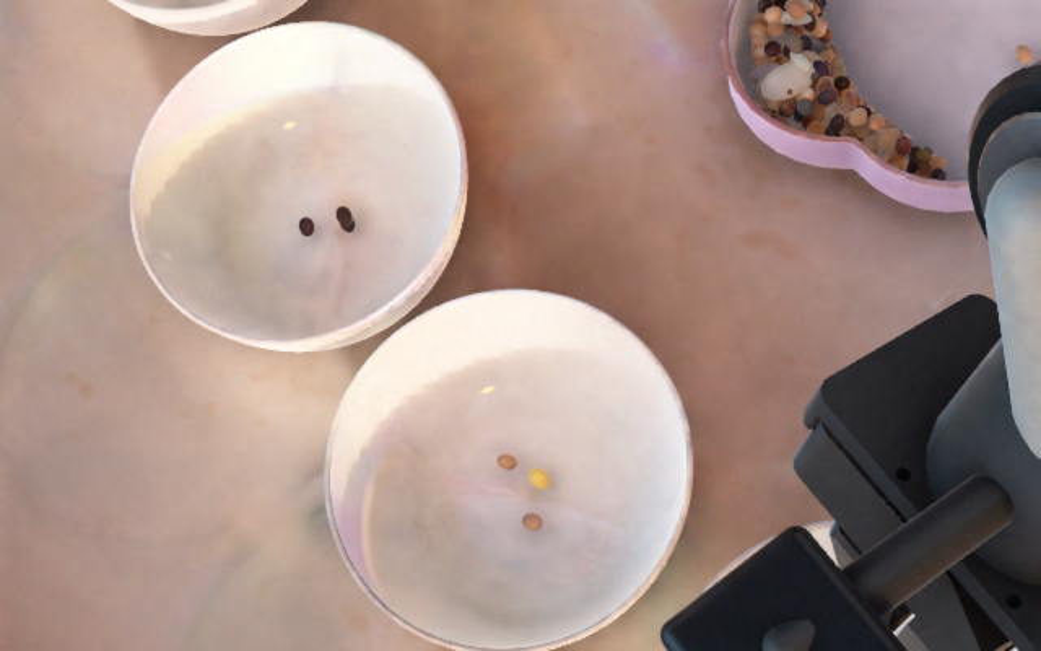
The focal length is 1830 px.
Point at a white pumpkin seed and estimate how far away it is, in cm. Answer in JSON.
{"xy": [801, 78], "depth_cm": 63.6}
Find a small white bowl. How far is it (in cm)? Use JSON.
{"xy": [301, 116], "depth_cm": 67.4}
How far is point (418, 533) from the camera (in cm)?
62.3
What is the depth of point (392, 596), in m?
0.59
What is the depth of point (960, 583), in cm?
45.2
